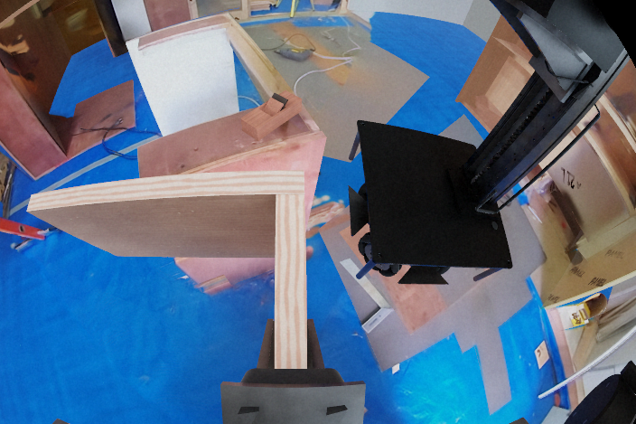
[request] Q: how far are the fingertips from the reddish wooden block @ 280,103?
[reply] 14.3 in.
